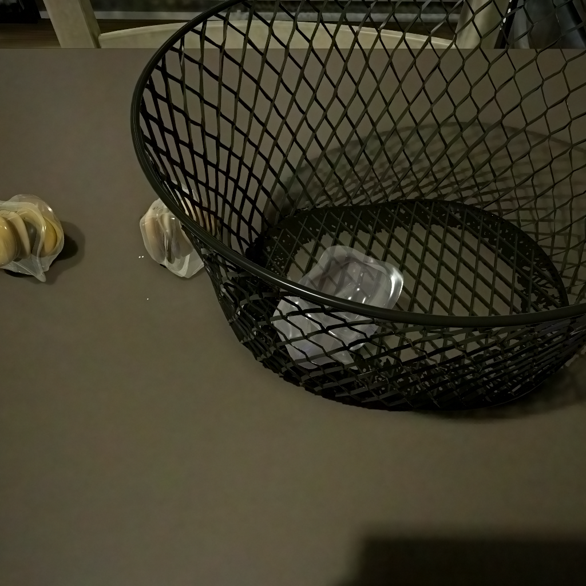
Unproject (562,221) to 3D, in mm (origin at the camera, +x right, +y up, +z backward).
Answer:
(139, 37, -283)

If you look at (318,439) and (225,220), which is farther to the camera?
(225,220)

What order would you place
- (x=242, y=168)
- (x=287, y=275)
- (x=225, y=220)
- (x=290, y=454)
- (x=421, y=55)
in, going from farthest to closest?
(x=421, y=55), (x=242, y=168), (x=225, y=220), (x=287, y=275), (x=290, y=454)

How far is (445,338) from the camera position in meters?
0.142

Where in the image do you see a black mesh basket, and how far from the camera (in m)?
(301, 228), 0.279 m

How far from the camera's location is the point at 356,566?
184 mm

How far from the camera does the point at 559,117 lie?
1.114 feet

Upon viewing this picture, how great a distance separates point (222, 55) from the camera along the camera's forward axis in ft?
0.700

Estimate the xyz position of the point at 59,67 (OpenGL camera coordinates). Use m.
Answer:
(-0.163, 0.157, -0.385)

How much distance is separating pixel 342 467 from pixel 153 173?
0.127 m

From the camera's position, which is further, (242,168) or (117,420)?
(242,168)

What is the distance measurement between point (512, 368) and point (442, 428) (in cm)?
4.3

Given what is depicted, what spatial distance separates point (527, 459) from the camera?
0.676 feet

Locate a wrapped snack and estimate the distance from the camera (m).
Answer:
(27, 227), 0.246 m

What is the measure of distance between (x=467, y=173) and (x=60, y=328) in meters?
0.227

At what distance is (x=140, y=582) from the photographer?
182 millimetres

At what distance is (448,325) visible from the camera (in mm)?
120

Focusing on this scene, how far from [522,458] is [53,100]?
0.343m

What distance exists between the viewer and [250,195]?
0.983 feet
